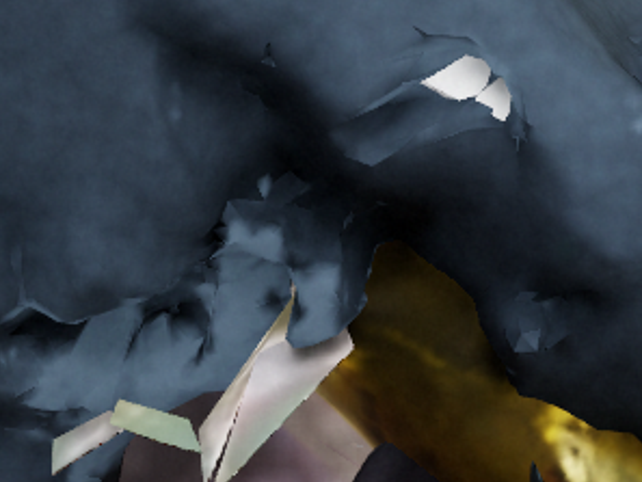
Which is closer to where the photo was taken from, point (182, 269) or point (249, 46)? Point (249, 46).
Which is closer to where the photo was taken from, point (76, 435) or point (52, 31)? Point (52, 31).
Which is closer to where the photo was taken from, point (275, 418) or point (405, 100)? Point (405, 100).
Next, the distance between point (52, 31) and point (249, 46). Approximately 0.8 inches.
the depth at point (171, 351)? Approximately 6.3 inches.
